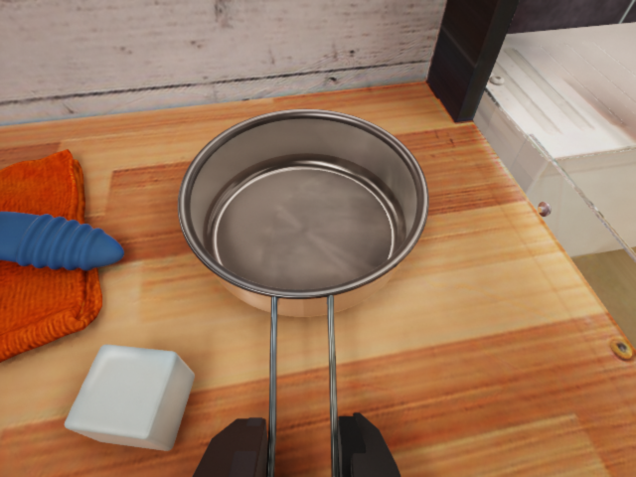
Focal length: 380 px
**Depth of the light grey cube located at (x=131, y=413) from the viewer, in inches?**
approximately 4.2 inches

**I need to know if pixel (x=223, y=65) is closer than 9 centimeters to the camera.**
no

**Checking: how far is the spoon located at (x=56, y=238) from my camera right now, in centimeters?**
approximately 14.9 centimeters

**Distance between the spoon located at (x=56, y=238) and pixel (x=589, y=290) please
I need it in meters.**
approximately 0.216 meters

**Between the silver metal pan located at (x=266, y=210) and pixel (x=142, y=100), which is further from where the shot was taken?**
pixel (x=142, y=100)

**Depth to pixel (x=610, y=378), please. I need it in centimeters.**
approximately 13.5 centimeters

